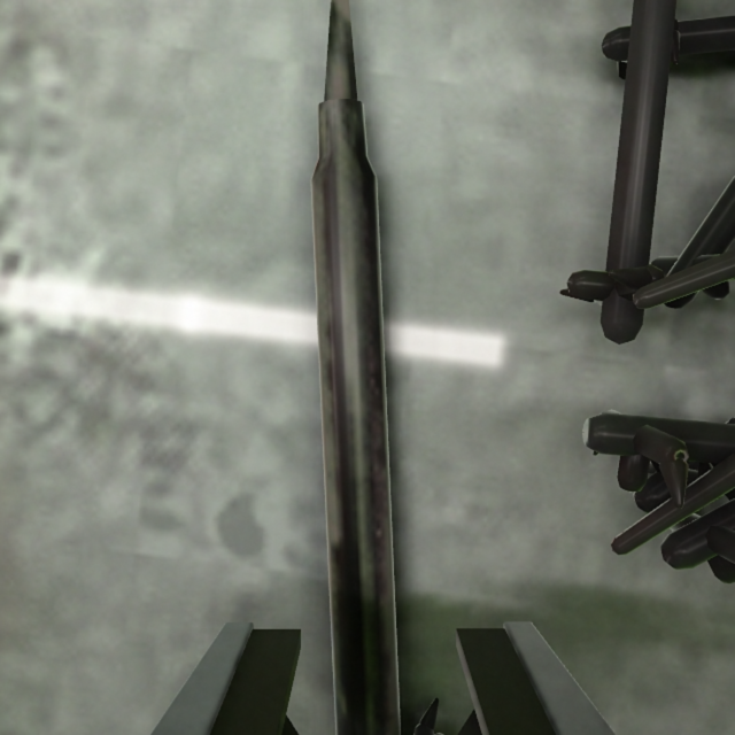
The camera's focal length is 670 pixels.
The lateral offset of the spot at [430, 211] from the gripper fingertips is 0.011 m to the right.
The approach-axis offset between the TCP and the spot at [430, 211] is 0.032 m.
Getting the TCP in line with the spot at [332, 730] takes 0.009 m to the left and 0.024 m down.
Seen from the wrist camera, the spot at [178, 688] is offset from the fingertips by 0.040 m to the left.
In camera coordinates, the spot at [178, 688] has a depth of 0.136 m.
The vertical component of the spot at [430, 211]'s offset from the gripper axis, in the wrist image, is 0.080 m up.
